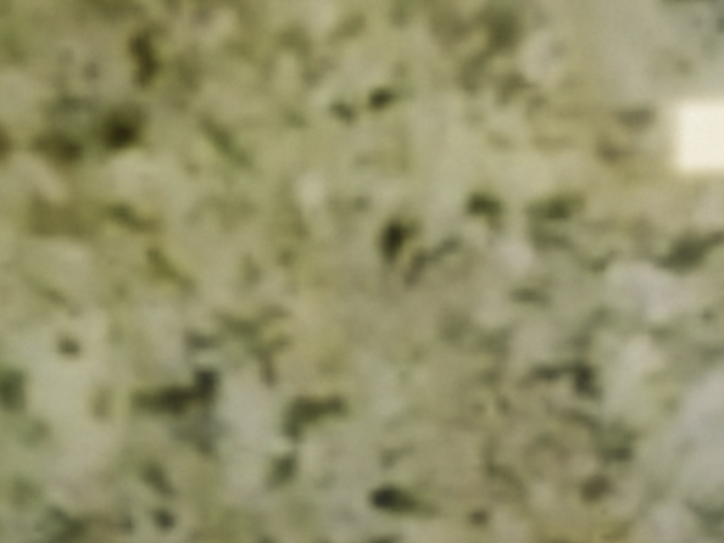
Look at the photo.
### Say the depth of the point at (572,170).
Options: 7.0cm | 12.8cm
12.8cm

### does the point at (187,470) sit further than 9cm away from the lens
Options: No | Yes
Yes

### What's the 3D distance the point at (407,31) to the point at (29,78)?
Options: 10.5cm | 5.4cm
5.4cm

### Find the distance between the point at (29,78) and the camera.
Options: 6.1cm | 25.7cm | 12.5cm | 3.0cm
12.5cm

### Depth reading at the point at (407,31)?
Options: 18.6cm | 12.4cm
12.4cm

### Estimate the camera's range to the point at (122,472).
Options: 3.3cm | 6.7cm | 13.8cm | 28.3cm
13.8cm

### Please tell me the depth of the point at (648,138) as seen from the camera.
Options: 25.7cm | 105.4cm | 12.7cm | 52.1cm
12.7cm

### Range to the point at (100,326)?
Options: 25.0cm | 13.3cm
13.3cm

